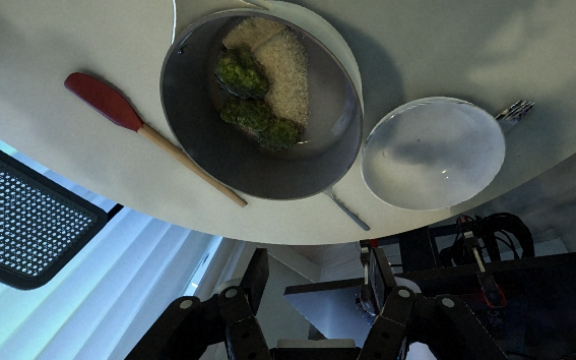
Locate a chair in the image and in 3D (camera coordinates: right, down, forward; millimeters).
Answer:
(66, 196), at (-677, 50, 915)

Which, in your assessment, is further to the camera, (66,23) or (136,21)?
(66,23)

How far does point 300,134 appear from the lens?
35.3cm

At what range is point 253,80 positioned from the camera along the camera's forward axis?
301 millimetres

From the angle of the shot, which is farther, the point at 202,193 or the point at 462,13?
the point at 202,193

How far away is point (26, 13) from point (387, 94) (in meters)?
0.472

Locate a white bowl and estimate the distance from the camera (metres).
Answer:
[444,172], 0.359 metres

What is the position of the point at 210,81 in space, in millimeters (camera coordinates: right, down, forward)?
(-93, -125, 338)

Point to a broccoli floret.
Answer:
(270,137)

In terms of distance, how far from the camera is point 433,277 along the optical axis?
16.82 inches

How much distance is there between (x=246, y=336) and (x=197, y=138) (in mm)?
260

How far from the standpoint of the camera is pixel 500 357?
82 millimetres

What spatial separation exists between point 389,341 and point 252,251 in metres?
1.709

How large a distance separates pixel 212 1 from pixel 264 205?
1.209 ft

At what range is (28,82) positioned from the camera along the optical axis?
1.478 feet

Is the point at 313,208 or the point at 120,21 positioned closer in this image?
the point at 120,21

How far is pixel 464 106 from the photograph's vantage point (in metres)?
0.276

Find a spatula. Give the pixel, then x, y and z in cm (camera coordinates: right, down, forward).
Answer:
(92, 94), at (-27.7, -12.6, 41.7)

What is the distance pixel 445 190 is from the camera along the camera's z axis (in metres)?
0.360

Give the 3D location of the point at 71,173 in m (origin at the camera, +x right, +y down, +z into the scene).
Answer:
(-0.422, -0.015, 0.582)

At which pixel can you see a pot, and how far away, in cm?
[239,169], 34.8 cm

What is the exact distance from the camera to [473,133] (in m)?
0.307
